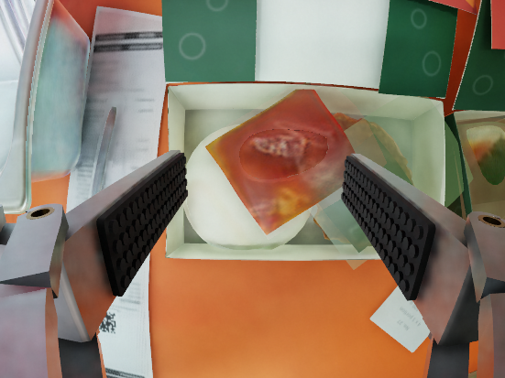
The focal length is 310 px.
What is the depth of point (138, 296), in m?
0.230
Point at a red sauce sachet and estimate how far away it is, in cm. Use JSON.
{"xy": [296, 179], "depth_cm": 18.0}
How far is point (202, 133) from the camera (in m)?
0.219
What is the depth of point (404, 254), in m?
0.070
